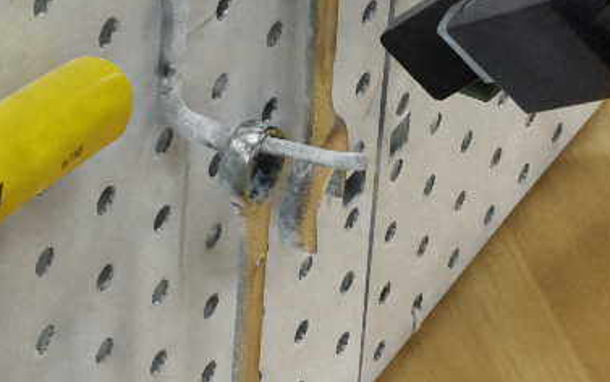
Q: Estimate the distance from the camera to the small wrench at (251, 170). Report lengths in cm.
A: 64.6
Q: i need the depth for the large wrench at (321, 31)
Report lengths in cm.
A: 66.8
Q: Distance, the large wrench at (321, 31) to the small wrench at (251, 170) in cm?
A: 4.4
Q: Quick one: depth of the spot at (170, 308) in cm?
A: 69.4
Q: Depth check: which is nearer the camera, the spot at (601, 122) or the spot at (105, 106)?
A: spot at (105, 106)
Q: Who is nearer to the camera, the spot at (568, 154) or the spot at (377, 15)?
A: spot at (377, 15)
